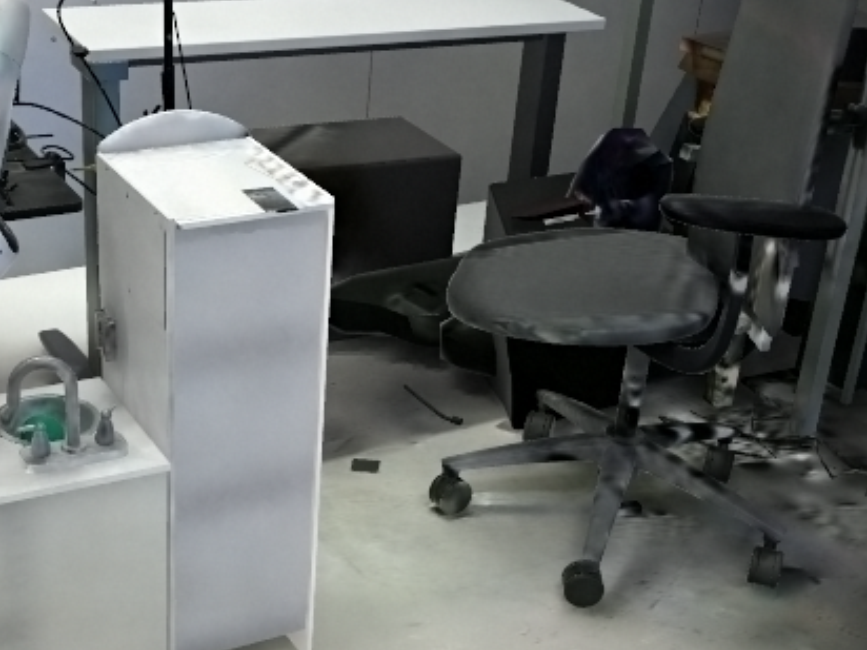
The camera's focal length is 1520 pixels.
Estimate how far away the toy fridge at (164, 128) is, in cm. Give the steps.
Physical size: about 20.0 cm
Edges: (109, 135), (233, 121)
Apparent size = sqrt((233 - 109)^2 + (135 - 121)^2) = 125 px
Depth = focal length * physical size / apparent size = 1520 * 20.0 / 125 = 243.2 cm
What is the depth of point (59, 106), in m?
3.765
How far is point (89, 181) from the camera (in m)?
3.133
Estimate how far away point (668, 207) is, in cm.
248.5
